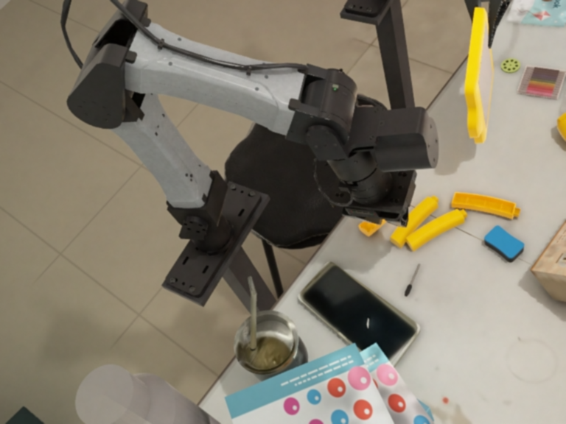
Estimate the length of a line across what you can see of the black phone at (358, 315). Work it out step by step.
Actual span: about 17.5 cm
Endpoints: (310, 280), (406, 351)
Span in pixels = sqrt((406 - 310)^2 + (351 - 280)^2) = 119 px
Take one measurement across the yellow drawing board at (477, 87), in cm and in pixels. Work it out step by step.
Actual span: about 16.5 cm
Endpoints: (472, 137), (486, 13)
Span in pixels = sqrt((486 - 472)^2 + (137 - 13)^2) = 125 px
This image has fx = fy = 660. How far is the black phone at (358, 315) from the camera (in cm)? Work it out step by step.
Distance from the camera = focal length * actual span / span in pixels = 660 * 17.5 / 119 = 97.1 cm
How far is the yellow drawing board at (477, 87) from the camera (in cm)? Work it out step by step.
Distance from the camera = focal length * actual span / span in pixels = 660 * 16.5 / 125 = 87.1 cm
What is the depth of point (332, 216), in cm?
127.5
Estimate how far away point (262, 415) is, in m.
0.680
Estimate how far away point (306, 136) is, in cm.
69.9
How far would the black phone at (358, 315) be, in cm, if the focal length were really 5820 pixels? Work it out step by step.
Distance from the camera = focal length * actual span / span in pixels = 5820 * 17.5 / 119 = 855.9 cm
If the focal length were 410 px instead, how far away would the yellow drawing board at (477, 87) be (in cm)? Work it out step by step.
Distance from the camera = focal length * actual span / span in pixels = 410 * 16.5 / 125 = 54.1 cm
